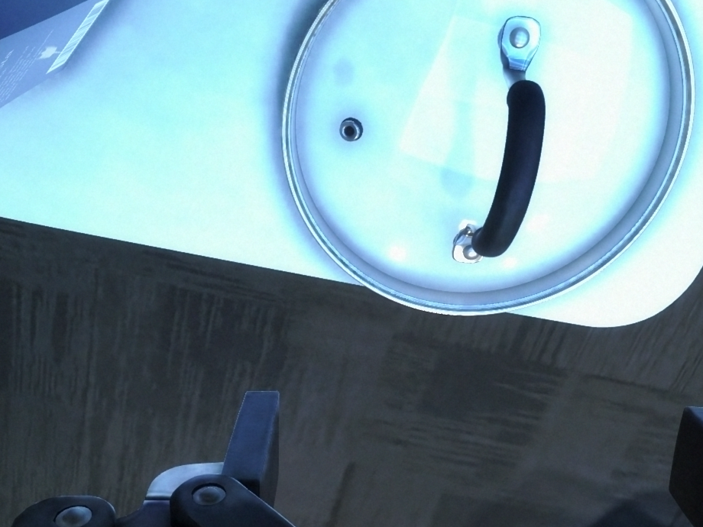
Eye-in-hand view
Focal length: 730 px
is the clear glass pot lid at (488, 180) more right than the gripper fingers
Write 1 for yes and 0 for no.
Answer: 1
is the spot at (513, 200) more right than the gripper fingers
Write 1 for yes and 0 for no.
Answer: 1
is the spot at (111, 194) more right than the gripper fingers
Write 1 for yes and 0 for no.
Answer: 0
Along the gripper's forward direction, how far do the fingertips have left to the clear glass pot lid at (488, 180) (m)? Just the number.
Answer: 0.134
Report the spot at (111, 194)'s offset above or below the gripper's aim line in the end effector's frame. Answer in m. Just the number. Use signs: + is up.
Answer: 0.023
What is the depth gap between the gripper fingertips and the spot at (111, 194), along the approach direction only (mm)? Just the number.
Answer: 165
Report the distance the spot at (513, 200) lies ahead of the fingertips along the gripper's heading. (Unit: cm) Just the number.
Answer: 9.1
